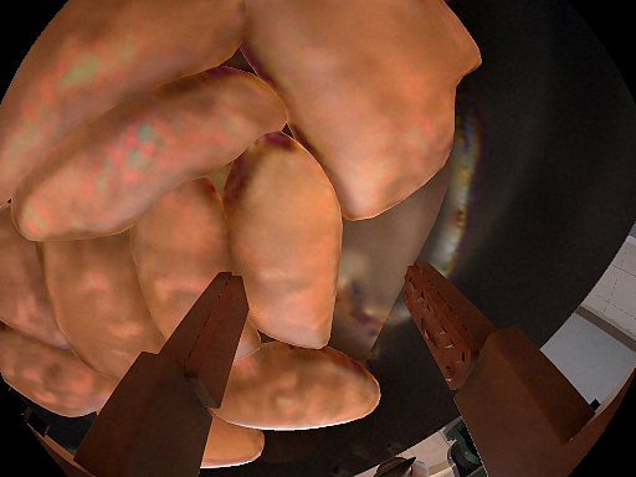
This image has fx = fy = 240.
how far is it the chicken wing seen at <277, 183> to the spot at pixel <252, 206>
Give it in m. 0.009 m
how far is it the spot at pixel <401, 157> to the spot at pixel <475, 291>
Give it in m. 0.070 m
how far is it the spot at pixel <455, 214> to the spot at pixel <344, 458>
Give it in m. 0.140 m
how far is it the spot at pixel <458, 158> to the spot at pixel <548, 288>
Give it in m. 0.067 m
